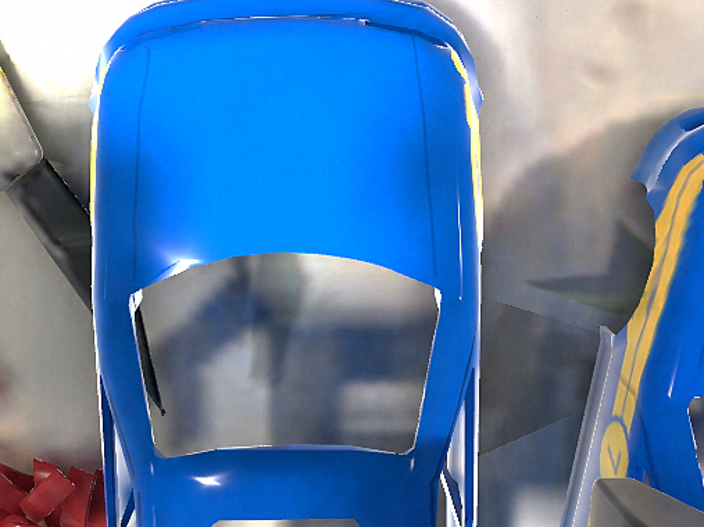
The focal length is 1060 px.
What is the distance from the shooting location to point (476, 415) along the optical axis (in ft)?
0.445

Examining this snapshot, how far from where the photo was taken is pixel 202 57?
128mm

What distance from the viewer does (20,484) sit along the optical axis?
6.47 inches

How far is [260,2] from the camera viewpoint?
5.31 inches

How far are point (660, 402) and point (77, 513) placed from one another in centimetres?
8.8

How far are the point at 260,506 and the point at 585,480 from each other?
53 mm

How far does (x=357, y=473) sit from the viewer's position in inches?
4.77

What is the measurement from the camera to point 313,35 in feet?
0.419

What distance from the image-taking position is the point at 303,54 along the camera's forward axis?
0.418ft

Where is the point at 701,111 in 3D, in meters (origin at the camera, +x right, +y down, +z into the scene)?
(0.048, -0.021, 0.146)

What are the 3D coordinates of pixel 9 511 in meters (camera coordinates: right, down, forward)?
(-0.053, 0.038, 0.164)

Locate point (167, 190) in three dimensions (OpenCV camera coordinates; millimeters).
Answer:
(-22, -9, 128)

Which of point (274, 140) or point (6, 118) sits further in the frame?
point (6, 118)

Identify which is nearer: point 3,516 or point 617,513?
point 617,513

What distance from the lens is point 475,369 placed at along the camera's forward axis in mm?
133

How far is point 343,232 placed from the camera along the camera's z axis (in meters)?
0.128

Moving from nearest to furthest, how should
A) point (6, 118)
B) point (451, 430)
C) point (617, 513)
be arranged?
point (617, 513)
point (451, 430)
point (6, 118)

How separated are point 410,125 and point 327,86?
0.011 m

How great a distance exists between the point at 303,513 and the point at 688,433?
4.9 cm

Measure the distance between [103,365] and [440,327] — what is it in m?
0.041

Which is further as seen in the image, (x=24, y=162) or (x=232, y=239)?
(x=24, y=162)

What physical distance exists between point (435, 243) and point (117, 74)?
1.73 inches

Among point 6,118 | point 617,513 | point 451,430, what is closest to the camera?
point 617,513
